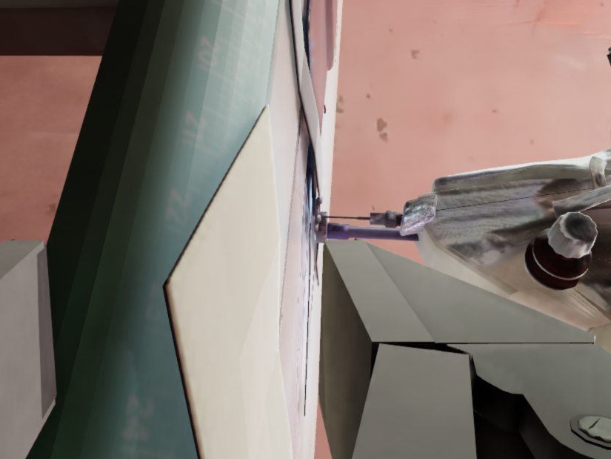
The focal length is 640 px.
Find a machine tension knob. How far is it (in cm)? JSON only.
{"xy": [567, 237], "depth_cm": 27.1}
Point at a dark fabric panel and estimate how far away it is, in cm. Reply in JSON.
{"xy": [317, 35], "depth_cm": 34.6}
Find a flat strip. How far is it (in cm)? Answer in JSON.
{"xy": [310, 108], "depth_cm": 29.8}
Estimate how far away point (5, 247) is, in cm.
9.2
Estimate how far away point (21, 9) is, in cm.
53.6
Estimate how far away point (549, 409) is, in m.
0.050
